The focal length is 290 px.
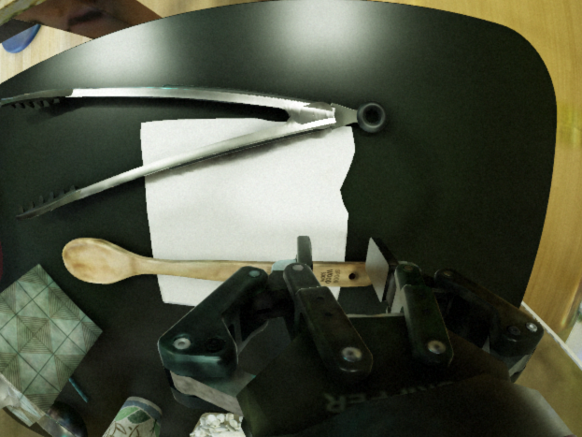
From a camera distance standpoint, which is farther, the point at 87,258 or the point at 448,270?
the point at 87,258

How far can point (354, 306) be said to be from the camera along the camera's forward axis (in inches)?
10.31

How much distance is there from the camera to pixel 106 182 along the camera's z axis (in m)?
0.196

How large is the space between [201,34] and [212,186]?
12.0cm

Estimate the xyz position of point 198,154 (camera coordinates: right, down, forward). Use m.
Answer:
(-0.064, -0.044, 0.193)

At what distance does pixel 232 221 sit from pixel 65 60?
0.715 ft

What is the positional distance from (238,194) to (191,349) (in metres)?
0.160

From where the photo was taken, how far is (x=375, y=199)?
22.7 centimetres

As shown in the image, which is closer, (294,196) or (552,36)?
(294,196)

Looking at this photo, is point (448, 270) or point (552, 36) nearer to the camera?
point (448, 270)

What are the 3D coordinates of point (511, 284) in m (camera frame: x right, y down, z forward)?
(0.249, 0.075, 0.260)

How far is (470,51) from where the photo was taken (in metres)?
0.184

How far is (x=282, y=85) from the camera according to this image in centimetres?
19.8

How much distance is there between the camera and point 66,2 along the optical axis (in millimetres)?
168

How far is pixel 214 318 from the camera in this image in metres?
0.088

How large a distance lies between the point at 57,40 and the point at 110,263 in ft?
3.913

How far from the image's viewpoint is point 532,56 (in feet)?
0.587
